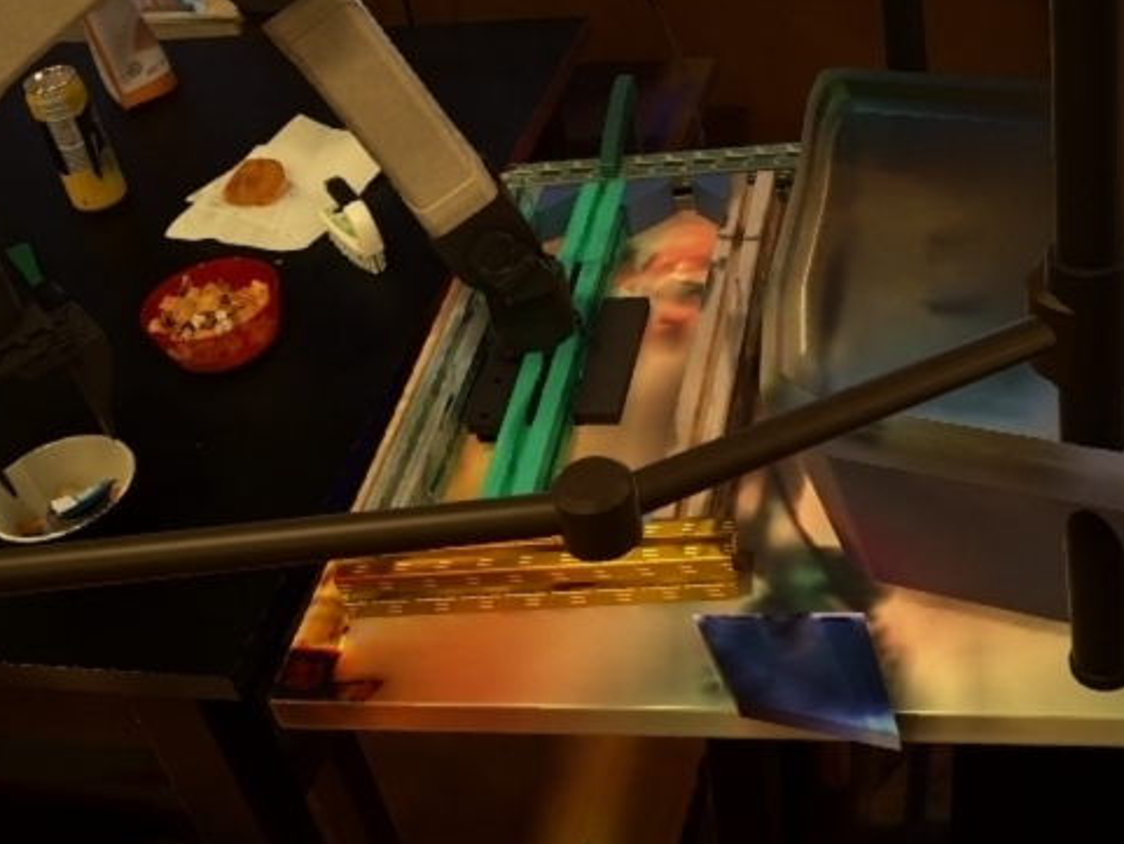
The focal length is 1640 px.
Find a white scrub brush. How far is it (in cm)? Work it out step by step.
Pixel: (358, 223)
Endpoints: (327, 180), (374, 273)
Span in pixels = √((374 − 327)² + (273 − 180)²) = 104 px
Actual span ≈ 9.5 cm
Distance from the camera = focal length × actual span / span in pixels = 1640 × 9.5 / 104 = 149.8 cm
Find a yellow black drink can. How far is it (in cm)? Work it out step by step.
Pixel: (71, 118)
Endpoints: (44, 68), (105, 210)
Span in pixels = √((105 − 44)² + (210 − 68)²) = 155 px
Actual span ≈ 14.8 cm
Distance from the camera = focal length × actual span / span in pixels = 1640 × 14.8 / 155 = 156.6 cm
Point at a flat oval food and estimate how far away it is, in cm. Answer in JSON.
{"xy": [248, 185], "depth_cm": 161.3}
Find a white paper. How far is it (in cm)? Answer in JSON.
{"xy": [328, 150], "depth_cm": 166.0}
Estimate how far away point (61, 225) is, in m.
1.65
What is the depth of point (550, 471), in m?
1.13
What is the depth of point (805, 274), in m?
0.98
